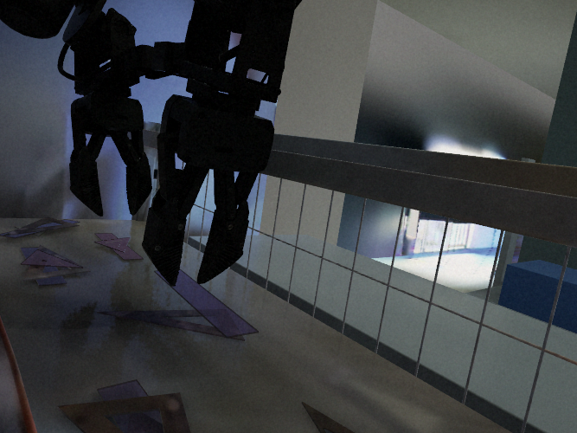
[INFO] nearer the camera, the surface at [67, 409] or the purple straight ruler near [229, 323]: the surface at [67, 409]
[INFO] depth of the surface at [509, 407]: 36.6 cm
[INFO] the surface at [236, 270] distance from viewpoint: 69.7 cm
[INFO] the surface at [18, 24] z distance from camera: 55.0 cm
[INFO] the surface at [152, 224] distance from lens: 36.4 cm
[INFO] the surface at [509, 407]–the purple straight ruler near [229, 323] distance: 25.8 cm
